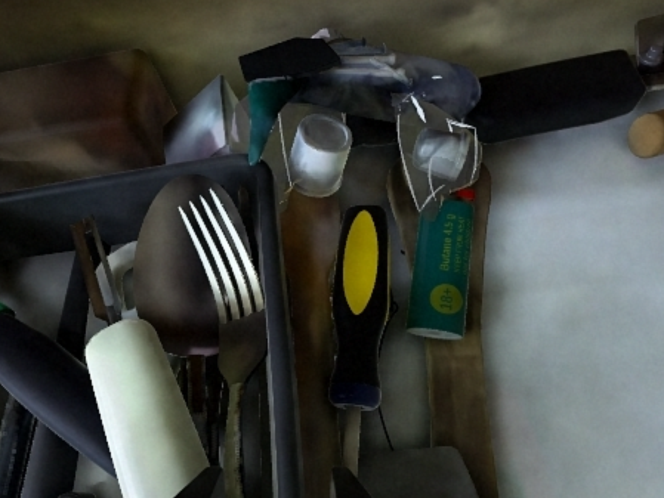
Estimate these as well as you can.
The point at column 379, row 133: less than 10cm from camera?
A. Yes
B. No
B
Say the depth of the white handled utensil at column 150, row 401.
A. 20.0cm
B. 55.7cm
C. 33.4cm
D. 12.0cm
D
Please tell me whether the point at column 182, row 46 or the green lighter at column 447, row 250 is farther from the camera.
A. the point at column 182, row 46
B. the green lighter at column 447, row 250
A
